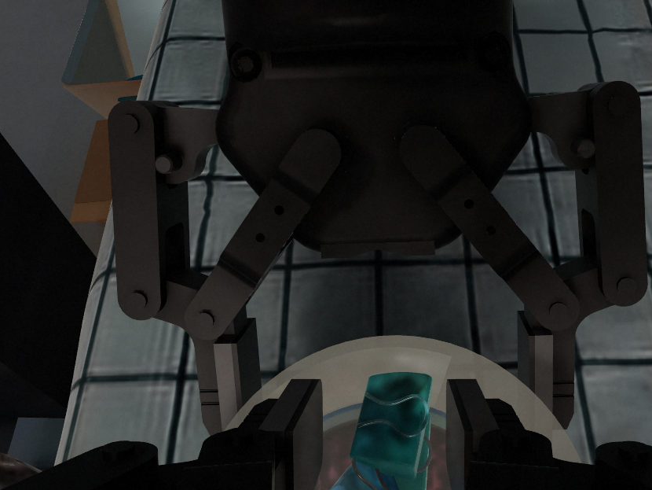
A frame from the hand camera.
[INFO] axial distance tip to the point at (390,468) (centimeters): 4.0
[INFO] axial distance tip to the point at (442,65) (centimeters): 2.1
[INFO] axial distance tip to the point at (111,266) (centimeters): 12.9
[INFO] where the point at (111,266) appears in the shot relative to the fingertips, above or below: above
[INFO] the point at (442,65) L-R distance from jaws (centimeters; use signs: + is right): 1.5
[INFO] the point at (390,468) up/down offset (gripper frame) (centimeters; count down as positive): 2.7
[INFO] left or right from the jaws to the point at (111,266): left
